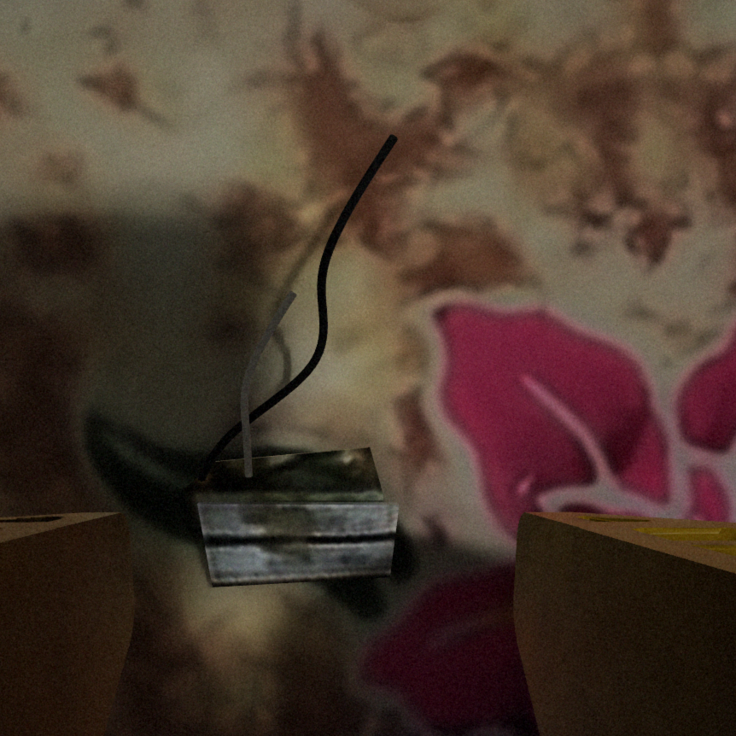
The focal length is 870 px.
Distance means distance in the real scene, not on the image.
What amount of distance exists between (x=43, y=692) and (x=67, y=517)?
18 mm

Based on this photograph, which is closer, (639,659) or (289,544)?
(639,659)

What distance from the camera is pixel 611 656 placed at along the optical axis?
6.8cm

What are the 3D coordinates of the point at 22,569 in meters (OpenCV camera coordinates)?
(-0.027, 0.016, 0.067)

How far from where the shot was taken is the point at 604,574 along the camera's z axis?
0.227 ft

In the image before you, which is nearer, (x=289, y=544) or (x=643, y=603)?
(x=643, y=603)

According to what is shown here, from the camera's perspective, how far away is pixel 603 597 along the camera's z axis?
0.069 m

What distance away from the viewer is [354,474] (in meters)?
0.116

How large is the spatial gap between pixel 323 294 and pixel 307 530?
34mm

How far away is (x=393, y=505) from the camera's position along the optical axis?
0.116 metres

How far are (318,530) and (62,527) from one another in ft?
0.161

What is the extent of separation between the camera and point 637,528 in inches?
2.95

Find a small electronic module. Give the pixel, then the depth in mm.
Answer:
[239, 519], 118 mm

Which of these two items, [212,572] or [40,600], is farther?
[212,572]

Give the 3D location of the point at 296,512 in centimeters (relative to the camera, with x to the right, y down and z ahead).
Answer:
(-1.0, 2.0, 11.7)

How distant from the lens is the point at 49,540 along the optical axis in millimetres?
72

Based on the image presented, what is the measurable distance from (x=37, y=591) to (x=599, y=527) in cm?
4.7

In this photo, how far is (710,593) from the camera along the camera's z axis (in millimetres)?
51
